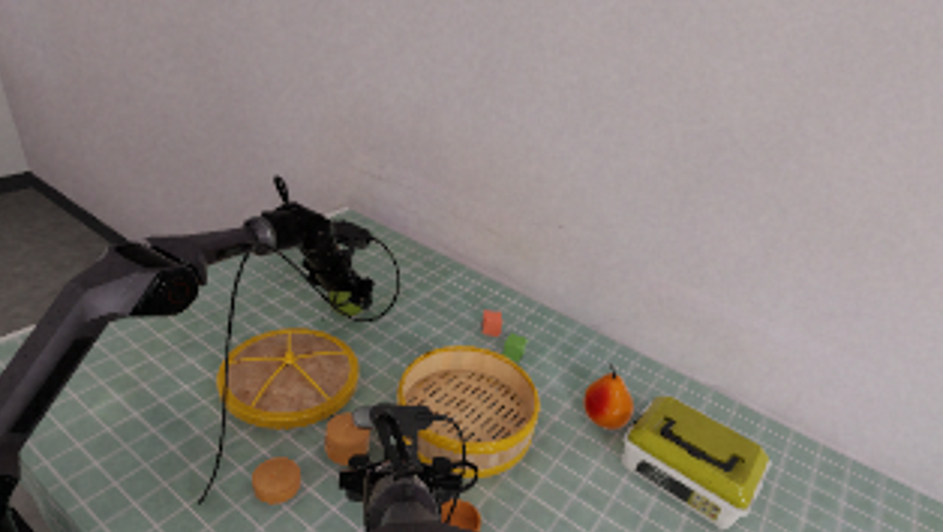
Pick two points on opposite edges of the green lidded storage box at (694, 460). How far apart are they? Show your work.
Real span: about 12.7 cm
Edge pixels: (672, 495), (717, 424)
Span in the image = sqrt((717 - 672)^2 + (495 - 424)^2) = 84 px
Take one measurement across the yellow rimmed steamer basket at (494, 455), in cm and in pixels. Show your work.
Real span: about 22.5 cm
Edge pixels: (424, 355), (528, 447)
Span in the image = sqrt((528 - 424)^2 + (447 - 355)^2) = 139 px
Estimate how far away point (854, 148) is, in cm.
79.2
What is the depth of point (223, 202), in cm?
183.8
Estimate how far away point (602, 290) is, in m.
1.123
